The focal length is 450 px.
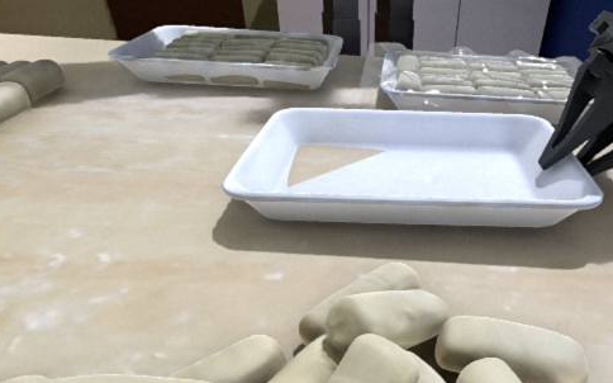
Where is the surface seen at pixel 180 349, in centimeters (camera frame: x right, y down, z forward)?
(-5.6, 7.5, 21.8)

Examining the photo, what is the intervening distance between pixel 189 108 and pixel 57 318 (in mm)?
301

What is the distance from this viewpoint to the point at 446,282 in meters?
0.242

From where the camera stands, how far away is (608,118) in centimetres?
27.1

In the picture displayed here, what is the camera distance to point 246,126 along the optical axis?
464mm

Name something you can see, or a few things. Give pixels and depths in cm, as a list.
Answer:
- white foam tray (476, 150): 39.0 cm

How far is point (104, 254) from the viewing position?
29.2cm

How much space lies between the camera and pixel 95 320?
0.794 ft

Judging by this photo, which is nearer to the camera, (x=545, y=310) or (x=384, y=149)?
(x=545, y=310)

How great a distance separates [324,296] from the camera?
241 millimetres

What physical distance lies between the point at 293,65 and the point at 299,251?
1.064 ft

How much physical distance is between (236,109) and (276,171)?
0.538 ft

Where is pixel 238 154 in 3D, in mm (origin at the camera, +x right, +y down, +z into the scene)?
(-50, -27, 409)

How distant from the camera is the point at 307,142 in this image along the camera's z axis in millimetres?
423

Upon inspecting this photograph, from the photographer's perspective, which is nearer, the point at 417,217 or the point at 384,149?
the point at 417,217

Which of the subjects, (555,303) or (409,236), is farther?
(409,236)

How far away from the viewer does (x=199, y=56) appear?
0.569 meters

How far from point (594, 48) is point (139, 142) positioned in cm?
39.6
